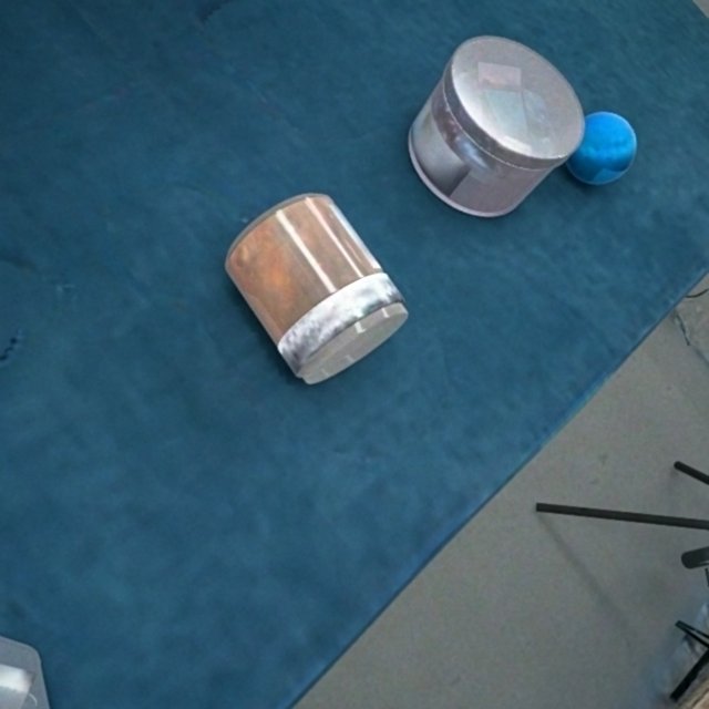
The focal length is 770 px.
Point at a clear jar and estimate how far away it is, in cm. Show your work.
Location: (309, 252)
Edges: (244, 297), (350, 225)
Span in pixels = √((350 − 244)² + (297 − 225)²) = 128 px
Physical span ≈ 6.8 cm
Distance from the camera = focal length × physical span ÷ span in pixels = 770 × 6.8 ÷ 128 = 40.9 cm
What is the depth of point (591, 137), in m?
0.554
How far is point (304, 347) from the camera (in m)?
0.384
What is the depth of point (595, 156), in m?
0.555
